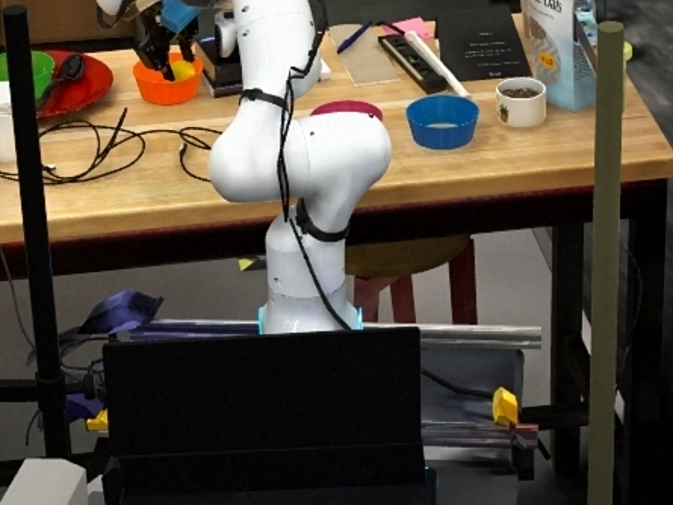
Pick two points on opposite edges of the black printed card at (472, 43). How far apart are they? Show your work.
True size ≈ 14.6 cm
Edge pixels: (435, 47), (520, 40)
Size in pixels = sqrt((520 - 435)^2 + (47 - 40)^2) = 85 px
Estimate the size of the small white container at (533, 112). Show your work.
True size ≈ 7.9 cm
Edge pixels: (496, 102), (545, 102)
Size in pixels = 545 - 496 = 49 px
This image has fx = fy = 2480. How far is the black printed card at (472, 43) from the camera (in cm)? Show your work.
Depth = focal length * true size / size in pixels = 2480 * 14.6 / 85 = 426.0 cm
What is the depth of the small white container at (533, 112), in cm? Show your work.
Depth = focal length * true size / size in pixels = 2480 * 7.9 / 49 = 399.8 cm
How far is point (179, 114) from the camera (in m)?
4.147
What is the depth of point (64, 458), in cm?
311.5
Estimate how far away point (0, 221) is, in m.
3.844
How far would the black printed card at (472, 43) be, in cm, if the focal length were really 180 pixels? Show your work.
Depth = focal length * true size / size in pixels = 180 * 14.6 / 85 = 30.9 cm
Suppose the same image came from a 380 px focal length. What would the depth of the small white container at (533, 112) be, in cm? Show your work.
Depth = focal length * true size / size in pixels = 380 * 7.9 / 49 = 61.3 cm
